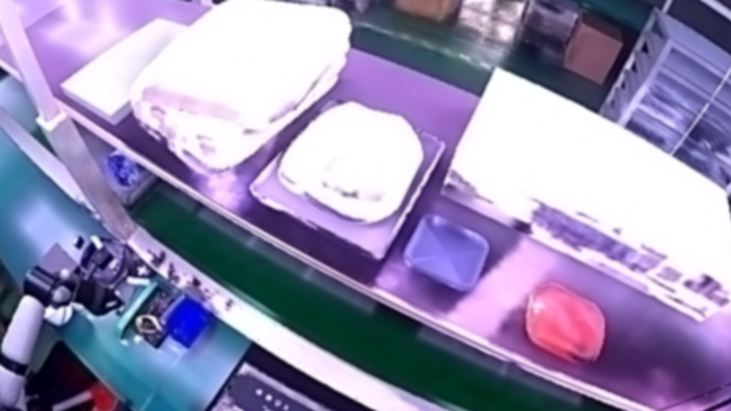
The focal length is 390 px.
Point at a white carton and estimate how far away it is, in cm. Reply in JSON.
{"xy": [639, 216], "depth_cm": 46.5}
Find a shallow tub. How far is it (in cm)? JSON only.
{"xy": [452, 264], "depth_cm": 48.7}
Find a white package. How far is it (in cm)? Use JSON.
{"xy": [366, 152], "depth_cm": 52.7}
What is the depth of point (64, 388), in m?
1.05
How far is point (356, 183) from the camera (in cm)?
49.6
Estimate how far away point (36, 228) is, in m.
0.99
